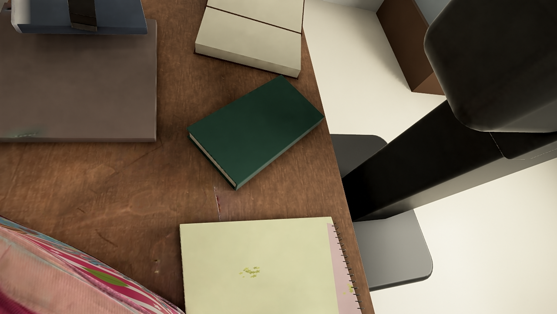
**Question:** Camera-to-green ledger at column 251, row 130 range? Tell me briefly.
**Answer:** Somewhere near 364 mm.

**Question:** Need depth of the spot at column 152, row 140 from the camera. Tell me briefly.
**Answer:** Close to 336 mm.

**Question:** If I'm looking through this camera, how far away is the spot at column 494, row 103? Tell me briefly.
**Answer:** Around 260 mm.

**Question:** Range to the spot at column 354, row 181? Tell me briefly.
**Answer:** Approximately 787 mm.

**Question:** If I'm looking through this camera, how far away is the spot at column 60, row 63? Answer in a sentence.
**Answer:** I'd estimate 342 mm.

